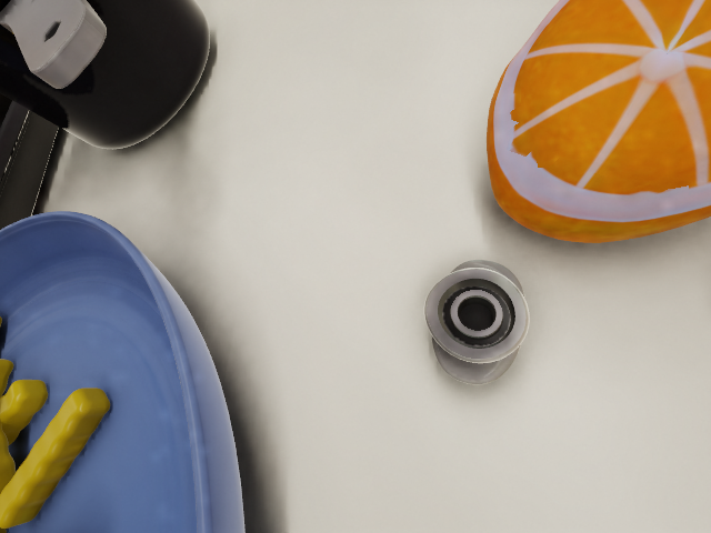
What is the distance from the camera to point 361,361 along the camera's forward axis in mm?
98

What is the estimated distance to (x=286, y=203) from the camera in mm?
129

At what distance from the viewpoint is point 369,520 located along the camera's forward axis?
0.277 ft

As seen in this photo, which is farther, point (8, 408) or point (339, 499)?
point (8, 408)

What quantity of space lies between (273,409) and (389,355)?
42mm

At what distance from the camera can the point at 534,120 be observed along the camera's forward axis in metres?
0.065

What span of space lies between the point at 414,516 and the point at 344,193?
9.9cm

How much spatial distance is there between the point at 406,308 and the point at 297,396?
45 mm

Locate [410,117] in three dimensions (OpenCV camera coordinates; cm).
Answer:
(2.0, -5.5, 12.1)

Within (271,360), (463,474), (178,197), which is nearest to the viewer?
(463,474)

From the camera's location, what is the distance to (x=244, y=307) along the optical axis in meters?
0.120

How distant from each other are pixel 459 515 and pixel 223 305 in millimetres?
99

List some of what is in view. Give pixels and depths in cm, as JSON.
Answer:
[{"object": "small grey cylinder", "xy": [480, 317], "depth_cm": 8.0}]

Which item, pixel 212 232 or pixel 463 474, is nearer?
pixel 463 474

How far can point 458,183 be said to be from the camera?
0.106 m

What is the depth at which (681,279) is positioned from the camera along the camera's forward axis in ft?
0.262

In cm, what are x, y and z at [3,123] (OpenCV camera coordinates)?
(-23.3, -9.4, 19.4)

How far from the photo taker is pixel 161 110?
0.542 feet
